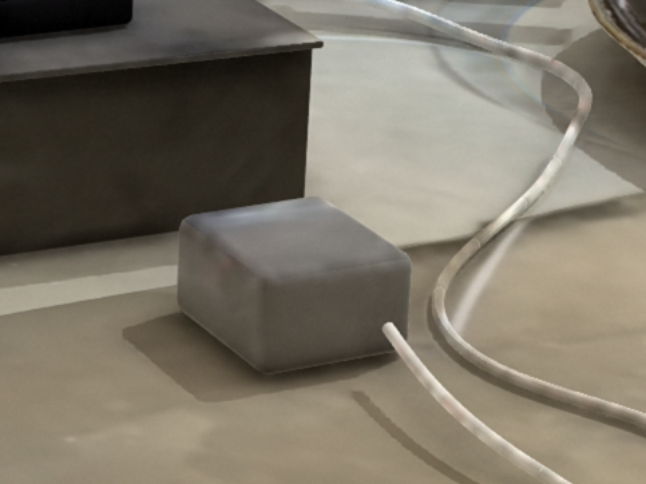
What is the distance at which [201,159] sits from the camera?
1034mm

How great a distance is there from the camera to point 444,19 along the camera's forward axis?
1250 millimetres

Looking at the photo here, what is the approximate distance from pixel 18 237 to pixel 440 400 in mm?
178

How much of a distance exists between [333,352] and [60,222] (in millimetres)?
120

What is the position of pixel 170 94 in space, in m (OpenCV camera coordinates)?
(-0.047, -0.046, 1.020)

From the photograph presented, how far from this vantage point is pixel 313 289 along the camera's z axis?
928 millimetres

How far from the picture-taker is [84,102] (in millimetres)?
1006

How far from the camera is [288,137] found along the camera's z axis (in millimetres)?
1047

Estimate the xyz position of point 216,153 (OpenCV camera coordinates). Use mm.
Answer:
(-34, -28, 1036)

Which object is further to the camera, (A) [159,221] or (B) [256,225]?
(A) [159,221]

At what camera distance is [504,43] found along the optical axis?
1238 millimetres

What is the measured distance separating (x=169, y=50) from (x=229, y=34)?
1.07 inches

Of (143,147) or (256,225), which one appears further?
(143,147)

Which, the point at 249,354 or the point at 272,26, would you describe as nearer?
the point at 249,354

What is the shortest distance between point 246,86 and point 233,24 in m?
0.021

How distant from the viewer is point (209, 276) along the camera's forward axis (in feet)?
3.119

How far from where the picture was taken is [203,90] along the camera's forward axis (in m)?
1.026

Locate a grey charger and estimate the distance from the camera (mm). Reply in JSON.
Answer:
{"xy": [309, 273], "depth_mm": 928}
